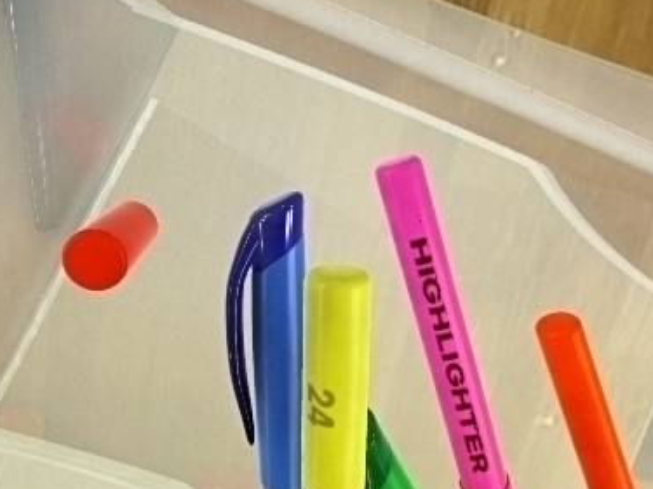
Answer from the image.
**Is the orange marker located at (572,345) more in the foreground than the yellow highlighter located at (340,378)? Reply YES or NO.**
NO.

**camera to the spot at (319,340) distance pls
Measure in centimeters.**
Approx. 6.7cm.

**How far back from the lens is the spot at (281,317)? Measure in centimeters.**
Approx. 9.9cm.

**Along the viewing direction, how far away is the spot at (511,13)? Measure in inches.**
Approx. 9.2in.

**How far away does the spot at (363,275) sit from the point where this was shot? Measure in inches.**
Approx. 2.6in.

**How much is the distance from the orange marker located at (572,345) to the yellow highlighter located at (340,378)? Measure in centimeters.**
Approx. 6.0cm.

